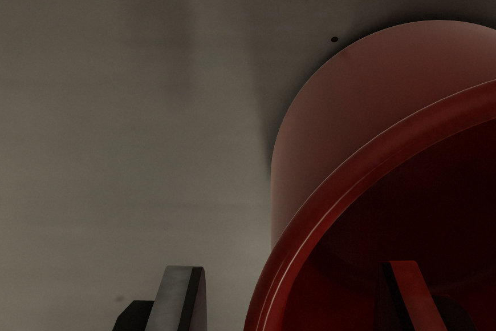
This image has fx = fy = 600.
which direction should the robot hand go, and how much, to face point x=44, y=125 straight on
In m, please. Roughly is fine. left by 0.06 and up by 0.02
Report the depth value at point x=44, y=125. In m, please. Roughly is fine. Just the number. 0.16
